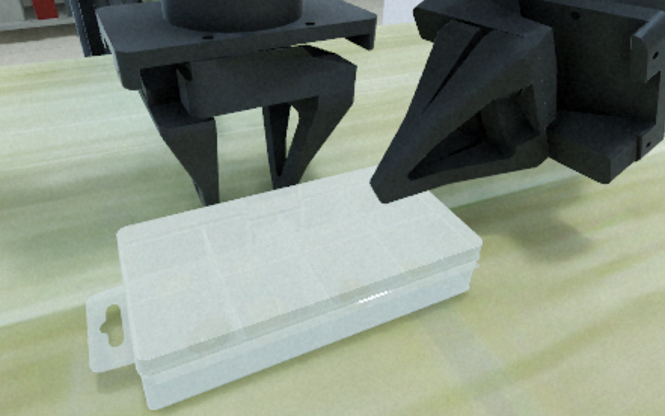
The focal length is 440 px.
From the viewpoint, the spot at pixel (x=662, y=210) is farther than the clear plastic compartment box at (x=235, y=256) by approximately 0.092 metres.
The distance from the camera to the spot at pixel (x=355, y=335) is 0.182 metres.
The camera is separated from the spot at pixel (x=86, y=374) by 0.159 metres.
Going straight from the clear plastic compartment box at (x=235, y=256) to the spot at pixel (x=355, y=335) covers 0.057 metres.
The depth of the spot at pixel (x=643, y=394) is 0.175 metres.
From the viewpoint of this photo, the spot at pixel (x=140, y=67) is 0.136 metres away.
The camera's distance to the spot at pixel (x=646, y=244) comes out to 0.238 metres.
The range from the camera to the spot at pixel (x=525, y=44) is 0.166 metres.
